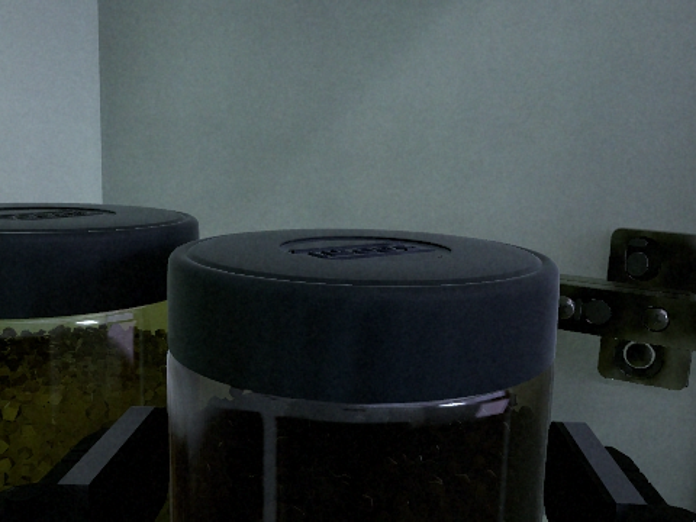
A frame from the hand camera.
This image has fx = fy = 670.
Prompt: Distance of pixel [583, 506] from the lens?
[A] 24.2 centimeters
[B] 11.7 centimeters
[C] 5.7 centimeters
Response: [B]

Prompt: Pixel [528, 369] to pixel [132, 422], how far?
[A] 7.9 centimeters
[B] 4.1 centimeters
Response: [A]

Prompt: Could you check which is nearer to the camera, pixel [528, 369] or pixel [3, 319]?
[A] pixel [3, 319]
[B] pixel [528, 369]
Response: [B]

